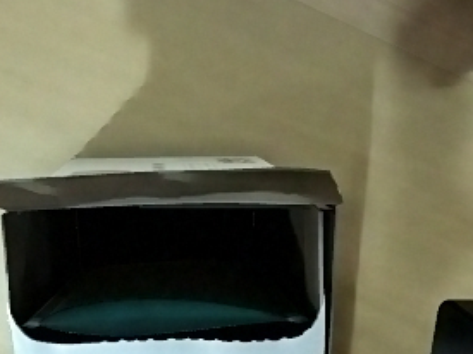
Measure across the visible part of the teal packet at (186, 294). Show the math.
True span: about 6.1 cm
Opposite edges: (43, 306), (276, 288)
Span in the image = sqrt((276 - 43)^2 + (306 - 288)^2) = 234 px
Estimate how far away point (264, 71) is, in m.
0.174
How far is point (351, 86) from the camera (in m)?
0.176
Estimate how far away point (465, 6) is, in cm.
17.2
